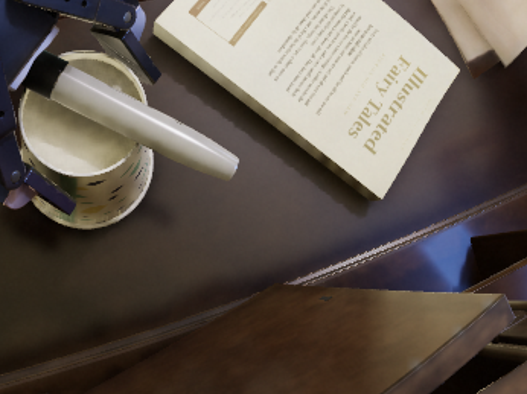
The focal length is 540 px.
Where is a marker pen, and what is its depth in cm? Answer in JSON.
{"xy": [186, 152], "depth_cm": 22.5}
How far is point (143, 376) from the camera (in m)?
0.272
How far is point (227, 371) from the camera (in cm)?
21.2
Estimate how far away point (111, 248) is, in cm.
32.9
